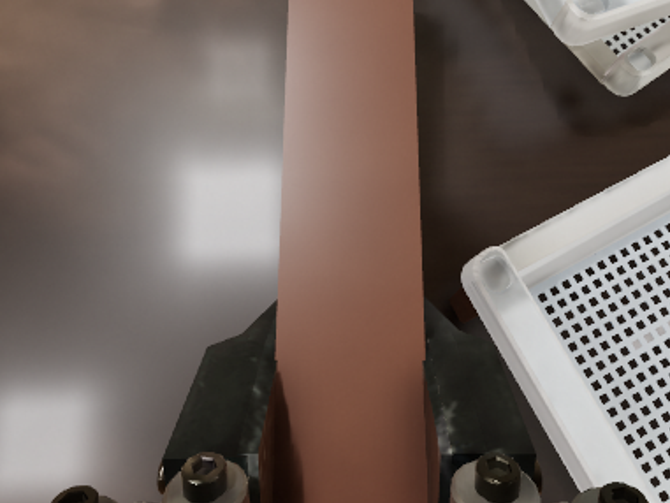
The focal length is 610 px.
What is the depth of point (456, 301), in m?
0.488
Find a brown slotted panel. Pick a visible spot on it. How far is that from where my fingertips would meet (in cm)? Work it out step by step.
Where the fingertips would meet: pixel (350, 299), depth ≈ 13.9 cm
Brown slotted panel: pixel (363, 50), depth ≈ 11.6 cm
Ahead = object depth − fingertip depth = 11.6 − 13.9 = -2.3 cm
Right of the fingertips ≈ 0.2 cm
Down from the fingertips ≈ -5.1 cm
Straight-line distance = √(ahead² + right² + down²) = √((-2.3)² + 0.2² + (-5.1)²) = 5.6 cm
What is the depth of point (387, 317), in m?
0.101
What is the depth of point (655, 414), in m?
0.437
